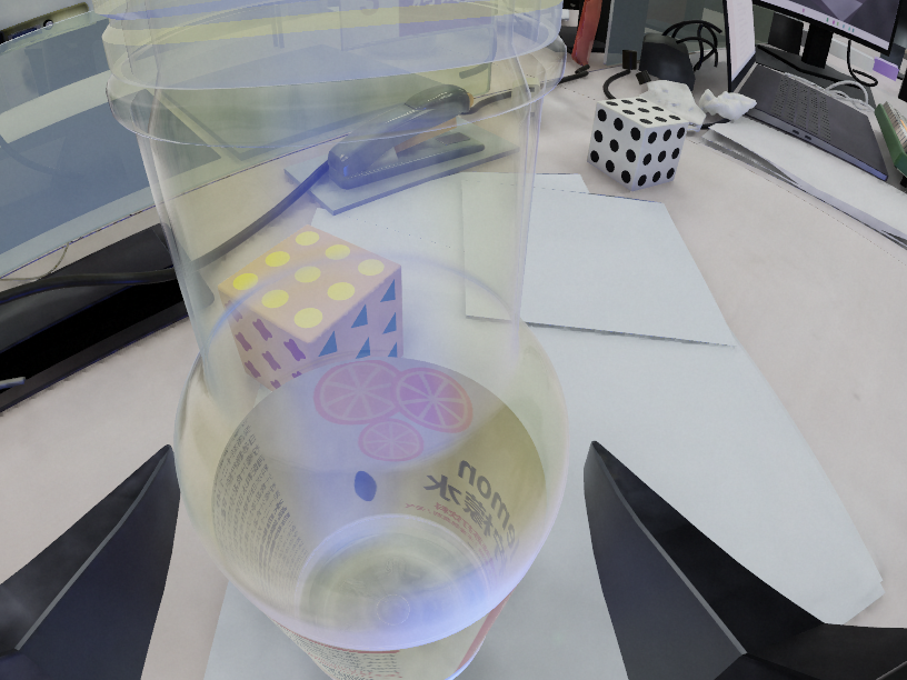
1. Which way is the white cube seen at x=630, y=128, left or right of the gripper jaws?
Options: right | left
right
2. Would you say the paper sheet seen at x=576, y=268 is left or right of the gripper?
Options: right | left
right
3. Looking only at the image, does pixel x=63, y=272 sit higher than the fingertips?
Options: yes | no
yes
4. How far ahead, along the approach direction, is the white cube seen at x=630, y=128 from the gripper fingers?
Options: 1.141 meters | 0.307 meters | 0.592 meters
0.307 meters
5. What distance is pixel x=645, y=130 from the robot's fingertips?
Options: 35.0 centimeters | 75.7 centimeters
35.0 centimeters
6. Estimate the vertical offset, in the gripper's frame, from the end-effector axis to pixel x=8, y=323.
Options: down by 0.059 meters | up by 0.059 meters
down by 0.059 meters
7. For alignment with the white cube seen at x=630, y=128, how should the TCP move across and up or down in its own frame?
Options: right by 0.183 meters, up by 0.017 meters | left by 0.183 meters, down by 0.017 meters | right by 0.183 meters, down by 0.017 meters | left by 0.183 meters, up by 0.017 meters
right by 0.183 meters, up by 0.017 meters
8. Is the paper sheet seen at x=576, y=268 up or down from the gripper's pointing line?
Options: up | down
down
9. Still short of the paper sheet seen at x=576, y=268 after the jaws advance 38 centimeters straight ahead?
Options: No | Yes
No
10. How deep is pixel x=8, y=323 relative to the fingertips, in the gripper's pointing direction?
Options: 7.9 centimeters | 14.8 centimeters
14.8 centimeters
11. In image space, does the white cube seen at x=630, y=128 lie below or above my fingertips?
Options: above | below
above
